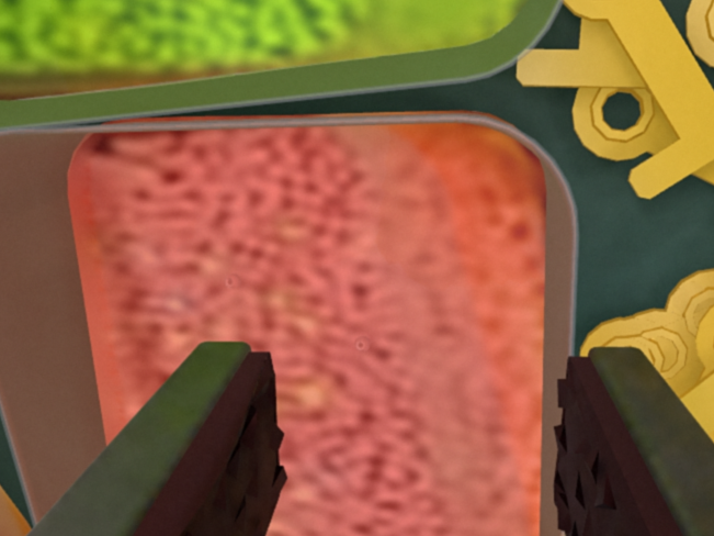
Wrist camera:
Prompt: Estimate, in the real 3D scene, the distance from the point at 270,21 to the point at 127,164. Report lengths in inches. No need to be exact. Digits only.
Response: 2

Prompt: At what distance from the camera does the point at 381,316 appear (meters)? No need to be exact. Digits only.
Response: 0.16

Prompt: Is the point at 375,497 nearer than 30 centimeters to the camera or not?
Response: yep

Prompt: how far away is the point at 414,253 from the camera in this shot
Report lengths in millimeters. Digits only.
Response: 159

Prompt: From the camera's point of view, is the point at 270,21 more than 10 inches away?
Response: nope

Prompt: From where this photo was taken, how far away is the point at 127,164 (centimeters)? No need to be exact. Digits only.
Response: 17

